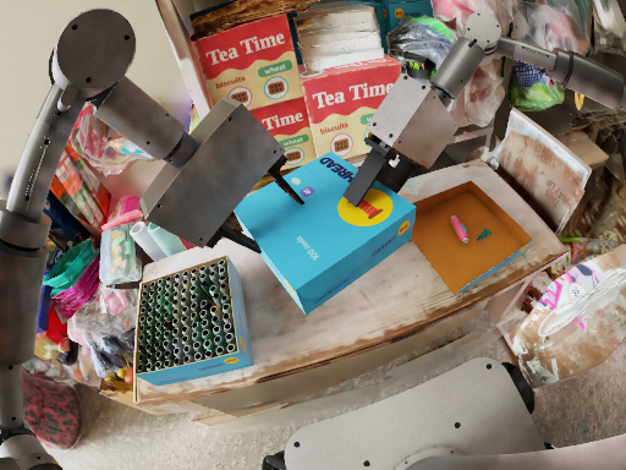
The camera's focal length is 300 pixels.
Which one's nearer, the blue thread box located at (237, 360) or the point at (142, 26)? Reply in plain English. That would be the blue thread box located at (237, 360).
How far into the scene is the point at (412, 240), counting from the camera (millimetres)? Reply in plain English. The camera is 539 mm from the point at (412, 240).
Hey, which is nearer the camera, the point at (318, 377) or the point at (322, 38)? Reply in plain English. Going with the point at (322, 38).
State how much farther from the camera the point at (312, 417) is than the point at (318, 313). I need it in millimetres. Reply in plain English. Just about 290 mm.
For this image, determine the depth of the point at (515, 320). I need it in millimetres. Reply in plain English. The depth is 826 mm.
how far apart the blue thread box located at (237, 360) and the point at (515, 320)
I need it in millimetres. Reply in plain English. 899 mm
